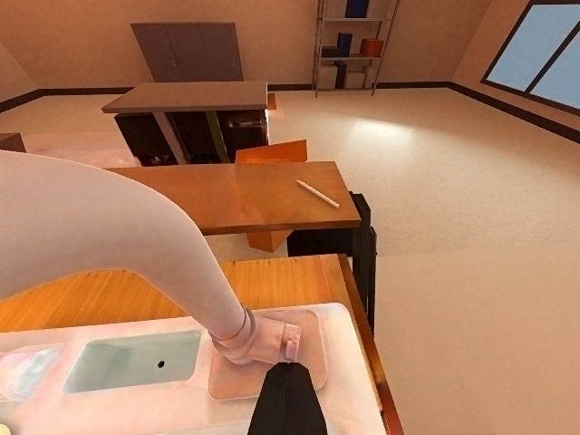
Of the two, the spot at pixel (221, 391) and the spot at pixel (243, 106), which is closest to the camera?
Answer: the spot at pixel (221, 391)
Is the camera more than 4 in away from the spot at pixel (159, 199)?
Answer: no
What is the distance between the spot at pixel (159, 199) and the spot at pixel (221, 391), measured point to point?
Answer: 6.0 in
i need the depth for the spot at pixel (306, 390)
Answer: 3.4 in
